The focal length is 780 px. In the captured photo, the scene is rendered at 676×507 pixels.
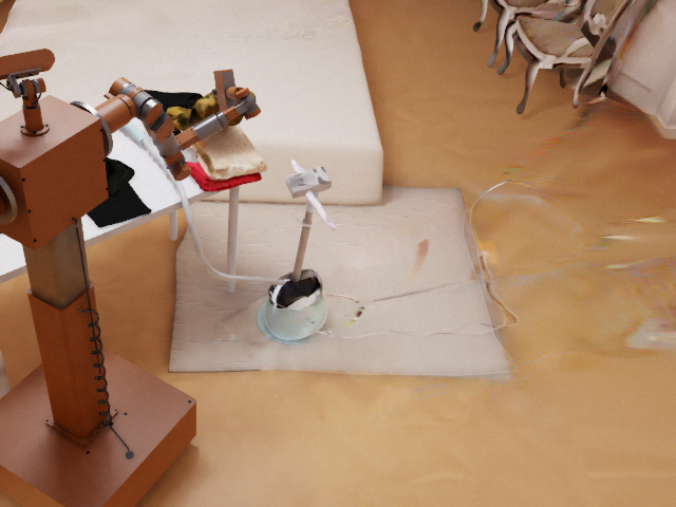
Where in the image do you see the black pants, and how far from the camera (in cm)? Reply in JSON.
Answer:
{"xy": [129, 207], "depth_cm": 281.9}

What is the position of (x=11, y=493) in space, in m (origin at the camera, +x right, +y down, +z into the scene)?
(-1.103, 0.811, 2.641)

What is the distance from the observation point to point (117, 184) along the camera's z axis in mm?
2878

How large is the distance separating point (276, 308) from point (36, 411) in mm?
1055

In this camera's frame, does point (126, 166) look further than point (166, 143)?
Yes

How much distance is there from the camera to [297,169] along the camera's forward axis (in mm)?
3070

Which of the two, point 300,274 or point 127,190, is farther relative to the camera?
point 300,274

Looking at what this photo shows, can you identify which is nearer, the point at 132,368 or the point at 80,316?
the point at 80,316

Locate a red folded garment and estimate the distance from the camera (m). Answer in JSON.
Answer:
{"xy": [196, 172], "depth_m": 2.973}

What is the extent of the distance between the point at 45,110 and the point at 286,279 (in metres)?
1.54

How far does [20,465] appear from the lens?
2539 millimetres

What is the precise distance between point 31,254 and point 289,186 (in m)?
1.09

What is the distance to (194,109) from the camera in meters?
2.86

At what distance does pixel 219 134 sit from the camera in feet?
10.19

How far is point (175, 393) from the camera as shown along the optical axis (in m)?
2.82

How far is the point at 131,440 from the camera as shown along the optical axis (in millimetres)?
2654

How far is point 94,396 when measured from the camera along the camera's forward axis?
256.6 centimetres

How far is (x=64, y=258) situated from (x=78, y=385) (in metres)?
0.52

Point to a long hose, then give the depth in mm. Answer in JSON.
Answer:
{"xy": [182, 194], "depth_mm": 2880}

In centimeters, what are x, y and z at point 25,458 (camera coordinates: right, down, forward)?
(-102.0, 67.1, 255.8)
